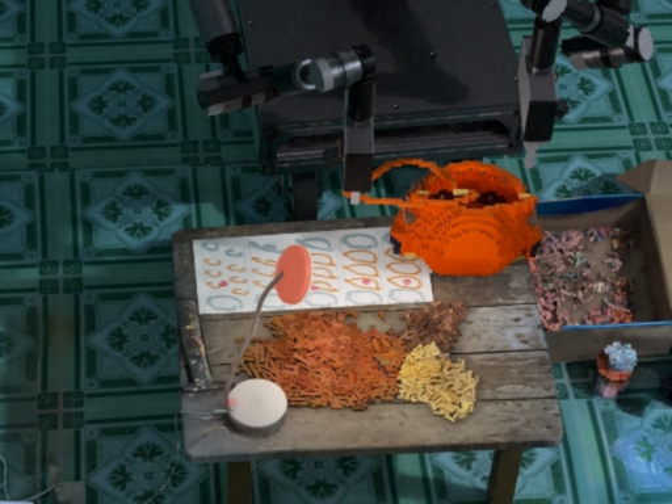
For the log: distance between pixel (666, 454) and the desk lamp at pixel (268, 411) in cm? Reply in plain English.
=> distance from pixel (666, 454) to the desk lamp at pixel (268, 411) is roughly 80 cm
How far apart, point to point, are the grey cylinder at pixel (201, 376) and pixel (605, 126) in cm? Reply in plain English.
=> As the crow flies, the grey cylinder at pixel (201, 376) to pixel (605, 126) is 126 cm.
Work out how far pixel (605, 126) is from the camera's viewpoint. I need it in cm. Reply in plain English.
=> Pixel (605, 126) sits 387 cm from the camera.
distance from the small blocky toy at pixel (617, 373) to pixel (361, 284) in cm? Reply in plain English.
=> A string stretched from the small blocky toy at pixel (617, 373) to pixel (361, 284) would measure 54 cm.
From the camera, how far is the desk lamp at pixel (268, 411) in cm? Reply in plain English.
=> The desk lamp at pixel (268, 411) is at a depth of 296 cm.
